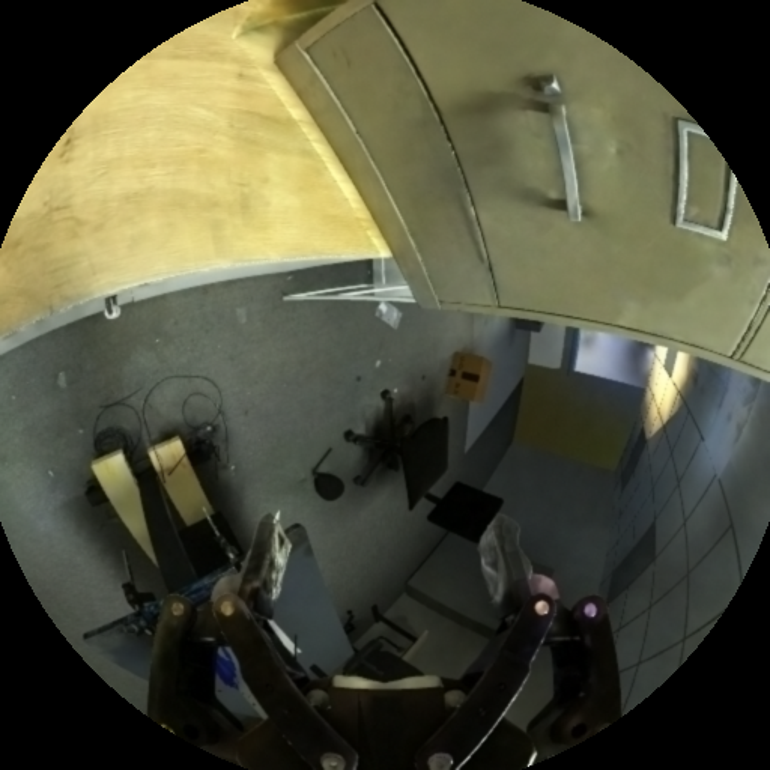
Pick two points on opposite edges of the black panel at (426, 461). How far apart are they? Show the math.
True span: about 54.9 cm
Edge pixels: (407, 500), (448, 419)
Span in the image = sqrt((448 - 407)^2 + (500 - 419)^2) = 91 px
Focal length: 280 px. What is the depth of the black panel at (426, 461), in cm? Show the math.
Depth = focal length * true span / span in the image = 280 * 54.9 / 91 = 168.9 cm
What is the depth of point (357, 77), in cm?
13.5
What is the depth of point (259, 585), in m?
0.07
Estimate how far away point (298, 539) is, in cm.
53.4
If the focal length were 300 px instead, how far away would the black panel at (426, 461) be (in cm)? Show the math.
Depth = focal length * true span / span in the image = 300 * 54.9 / 91 = 181.0 cm
